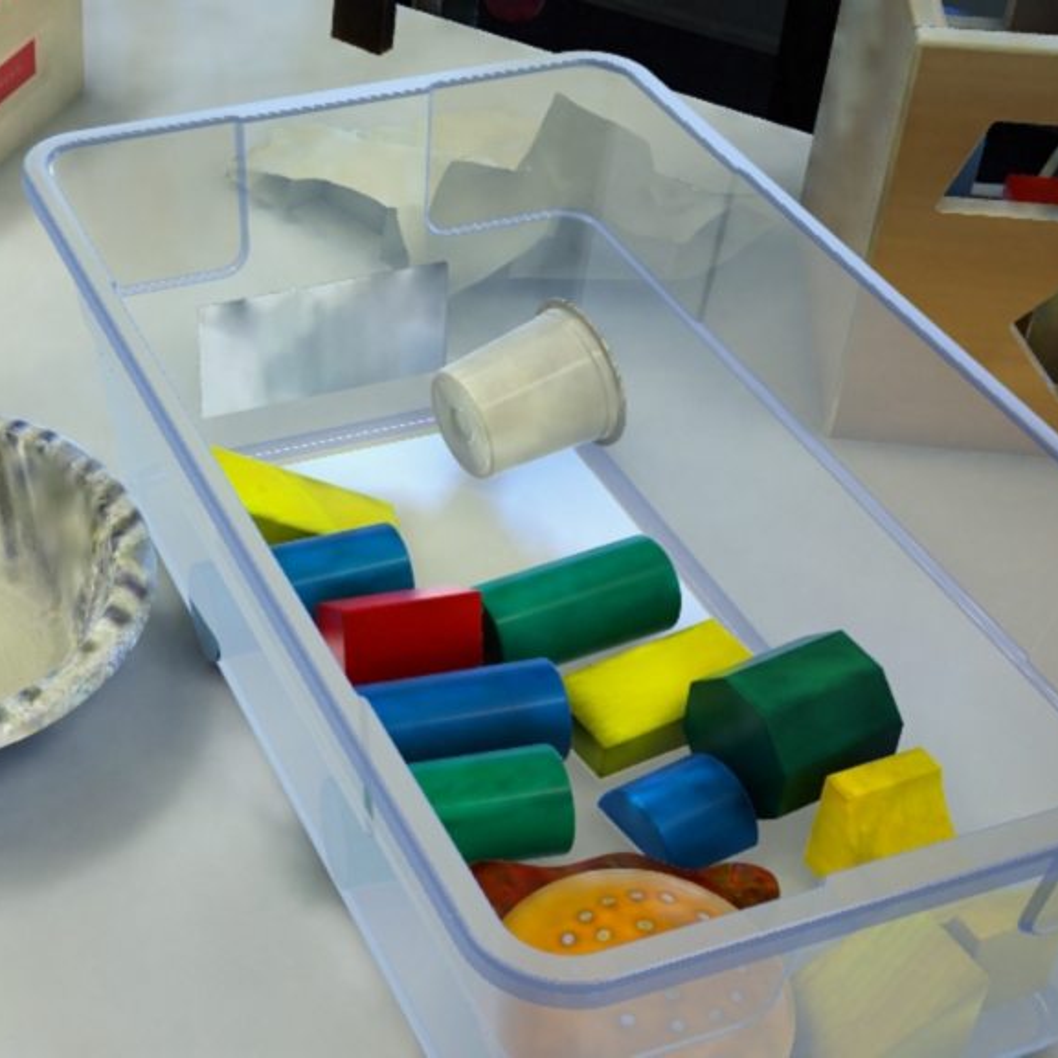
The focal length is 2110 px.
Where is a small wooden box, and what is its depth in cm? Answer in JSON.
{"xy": [13, 50], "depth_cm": 81.7}
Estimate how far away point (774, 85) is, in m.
1.866
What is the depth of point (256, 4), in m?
0.948
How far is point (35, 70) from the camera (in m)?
0.839
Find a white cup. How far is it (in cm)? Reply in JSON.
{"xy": [517, 421], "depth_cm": 64.7}
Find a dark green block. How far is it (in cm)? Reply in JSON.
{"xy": [781, 746], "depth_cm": 53.3}
